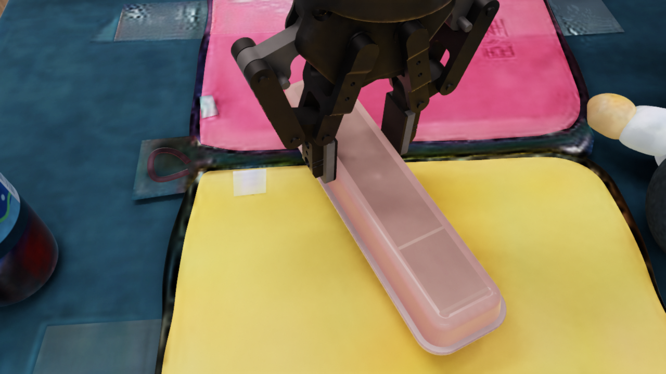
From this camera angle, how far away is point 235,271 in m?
0.334

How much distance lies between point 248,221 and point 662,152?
26.7 centimetres

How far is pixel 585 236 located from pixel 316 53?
214 millimetres

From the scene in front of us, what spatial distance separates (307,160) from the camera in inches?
12.64

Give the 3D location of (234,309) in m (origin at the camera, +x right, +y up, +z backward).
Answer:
(-0.057, -0.072, -0.320)

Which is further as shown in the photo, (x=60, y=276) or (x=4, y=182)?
(x=60, y=276)

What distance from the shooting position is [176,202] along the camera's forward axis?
0.370 m

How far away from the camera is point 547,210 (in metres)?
0.355

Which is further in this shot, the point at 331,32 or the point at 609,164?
the point at 609,164

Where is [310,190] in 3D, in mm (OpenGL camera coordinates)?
(-15, -3, -369)

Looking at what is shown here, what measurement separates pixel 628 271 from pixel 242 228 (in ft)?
0.781

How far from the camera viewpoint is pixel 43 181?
383 mm

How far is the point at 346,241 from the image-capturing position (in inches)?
13.58

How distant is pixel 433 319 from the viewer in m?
0.268

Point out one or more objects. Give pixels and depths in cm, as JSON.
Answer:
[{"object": "long pink box", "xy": [431, 293], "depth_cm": 27.4}]

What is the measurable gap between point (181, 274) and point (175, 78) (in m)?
0.181

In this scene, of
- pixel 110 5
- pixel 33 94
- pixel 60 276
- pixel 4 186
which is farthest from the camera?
pixel 110 5

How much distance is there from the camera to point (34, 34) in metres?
0.479
